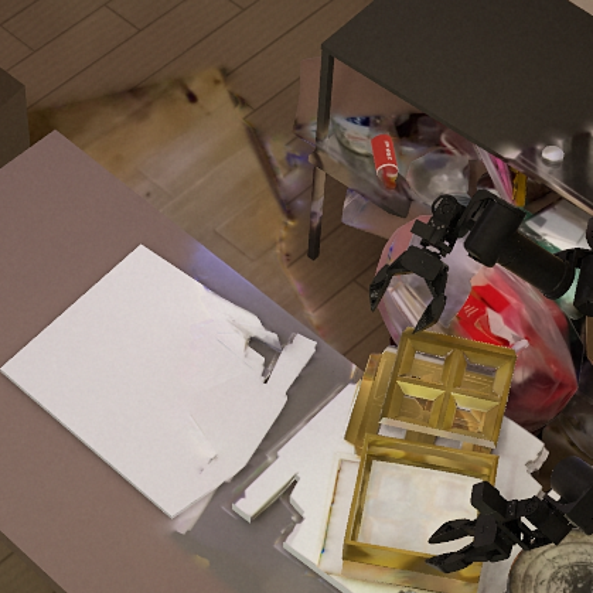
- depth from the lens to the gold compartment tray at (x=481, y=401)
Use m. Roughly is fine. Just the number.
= 4.4
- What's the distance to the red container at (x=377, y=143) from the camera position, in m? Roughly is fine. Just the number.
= 5.3
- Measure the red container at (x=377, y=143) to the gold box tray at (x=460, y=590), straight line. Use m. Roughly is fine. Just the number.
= 1.5
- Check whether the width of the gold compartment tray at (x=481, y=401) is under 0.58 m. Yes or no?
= Yes.
